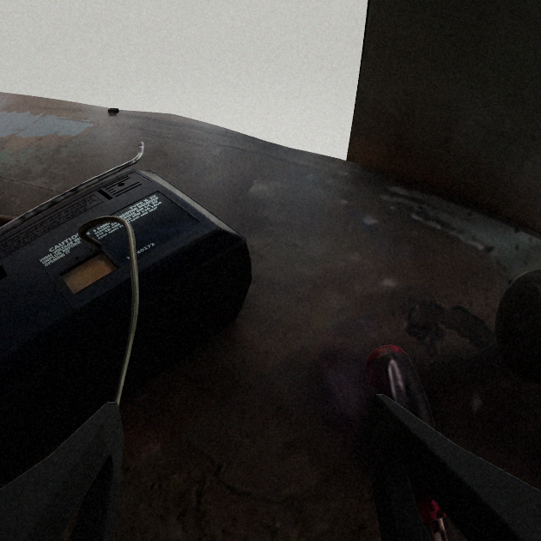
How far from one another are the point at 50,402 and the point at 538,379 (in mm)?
291

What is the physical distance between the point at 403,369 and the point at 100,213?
21.1cm

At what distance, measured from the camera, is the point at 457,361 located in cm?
29.6

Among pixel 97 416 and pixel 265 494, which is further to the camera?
pixel 265 494

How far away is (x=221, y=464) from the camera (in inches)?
9.32

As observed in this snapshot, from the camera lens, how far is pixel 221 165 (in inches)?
17.89

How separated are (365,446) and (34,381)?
0.654ft

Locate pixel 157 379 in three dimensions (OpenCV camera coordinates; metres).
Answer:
(-0.075, 0.072, 0.274)

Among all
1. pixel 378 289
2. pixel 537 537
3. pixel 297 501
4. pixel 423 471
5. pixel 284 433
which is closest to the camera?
pixel 537 537

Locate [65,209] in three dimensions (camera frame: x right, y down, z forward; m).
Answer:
(-0.135, -0.045, 0.265)

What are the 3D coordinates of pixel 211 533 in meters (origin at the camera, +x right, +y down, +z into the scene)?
(-0.030, 0.145, 0.207)

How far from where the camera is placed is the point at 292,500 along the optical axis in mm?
223

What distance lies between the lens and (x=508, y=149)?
398mm

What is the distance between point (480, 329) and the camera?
31.8 centimetres

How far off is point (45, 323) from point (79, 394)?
60 mm

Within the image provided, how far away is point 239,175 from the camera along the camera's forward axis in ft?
1.447

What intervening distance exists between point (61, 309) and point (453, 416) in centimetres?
25.3

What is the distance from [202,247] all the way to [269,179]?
209mm

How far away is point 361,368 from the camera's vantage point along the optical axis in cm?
28.8

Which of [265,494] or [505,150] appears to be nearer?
[265,494]

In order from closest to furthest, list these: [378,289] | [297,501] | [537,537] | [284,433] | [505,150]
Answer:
[537,537]
[297,501]
[284,433]
[378,289]
[505,150]

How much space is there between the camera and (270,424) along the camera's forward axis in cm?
25.7

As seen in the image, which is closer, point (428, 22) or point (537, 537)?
point (537, 537)
